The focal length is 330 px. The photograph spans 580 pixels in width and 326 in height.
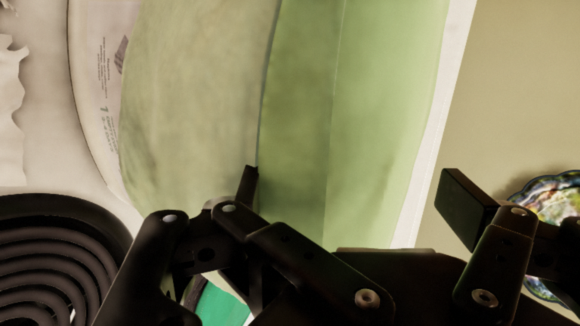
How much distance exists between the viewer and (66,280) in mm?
269

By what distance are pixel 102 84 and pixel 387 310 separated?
22.3cm

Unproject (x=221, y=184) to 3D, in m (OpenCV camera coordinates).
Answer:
(-0.033, 0.010, 0.158)

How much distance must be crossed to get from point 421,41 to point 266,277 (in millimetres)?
151

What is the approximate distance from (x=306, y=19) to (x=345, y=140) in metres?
0.051

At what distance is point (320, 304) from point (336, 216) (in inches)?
3.17

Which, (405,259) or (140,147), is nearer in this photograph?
(405,259)

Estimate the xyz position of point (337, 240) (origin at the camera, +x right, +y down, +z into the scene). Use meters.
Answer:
(0.023, 0.038, 0.162)

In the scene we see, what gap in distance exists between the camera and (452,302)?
7.3 centimetres

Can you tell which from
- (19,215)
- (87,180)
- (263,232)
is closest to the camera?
(263,232)

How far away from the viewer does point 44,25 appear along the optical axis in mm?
223

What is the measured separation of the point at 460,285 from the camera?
7.5 cm

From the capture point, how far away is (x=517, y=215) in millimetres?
110

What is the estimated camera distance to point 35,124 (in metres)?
0.232

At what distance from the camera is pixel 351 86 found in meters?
0.134

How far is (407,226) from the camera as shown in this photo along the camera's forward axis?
0.511 metres

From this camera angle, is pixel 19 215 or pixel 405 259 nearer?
pixel 405 259
